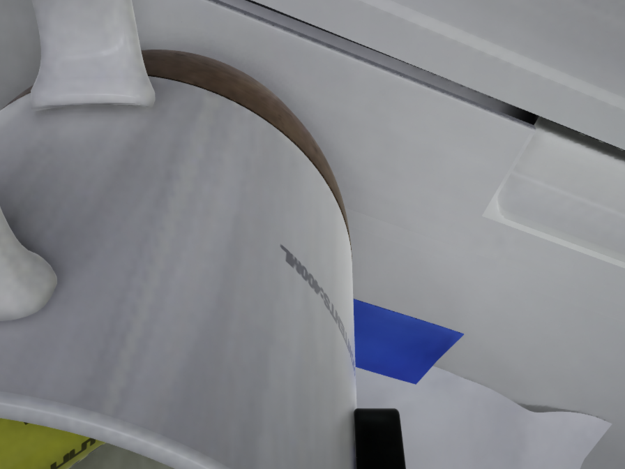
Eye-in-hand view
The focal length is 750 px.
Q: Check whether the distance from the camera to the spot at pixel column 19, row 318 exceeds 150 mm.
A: no
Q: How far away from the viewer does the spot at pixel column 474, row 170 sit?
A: approx. 198 mm
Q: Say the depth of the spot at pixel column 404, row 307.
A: approx. 222 mm
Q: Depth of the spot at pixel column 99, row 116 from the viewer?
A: approx. 124 mm
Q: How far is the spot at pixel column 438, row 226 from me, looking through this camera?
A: approx. 207 mm
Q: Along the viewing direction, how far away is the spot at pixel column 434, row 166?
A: approx. 198 mm
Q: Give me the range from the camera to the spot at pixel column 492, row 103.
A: approx. 192 mm
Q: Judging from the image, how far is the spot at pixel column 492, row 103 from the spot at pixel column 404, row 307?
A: approx. 66 mm
